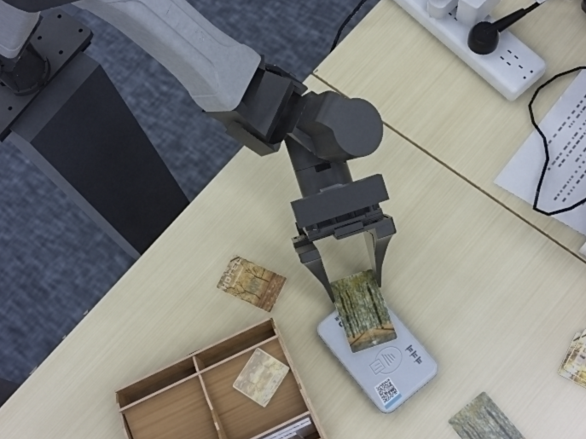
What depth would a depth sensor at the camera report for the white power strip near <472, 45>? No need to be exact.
around 38 in
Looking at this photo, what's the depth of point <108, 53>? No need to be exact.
around 77 in
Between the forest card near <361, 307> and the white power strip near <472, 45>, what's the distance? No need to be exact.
around 14 in
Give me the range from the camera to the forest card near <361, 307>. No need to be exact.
around 35 in
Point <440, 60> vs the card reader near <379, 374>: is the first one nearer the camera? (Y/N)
N
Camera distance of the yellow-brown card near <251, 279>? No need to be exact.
around 37 in
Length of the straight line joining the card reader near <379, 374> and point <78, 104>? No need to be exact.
around 21 in
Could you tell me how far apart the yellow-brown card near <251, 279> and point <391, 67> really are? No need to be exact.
around 13 in
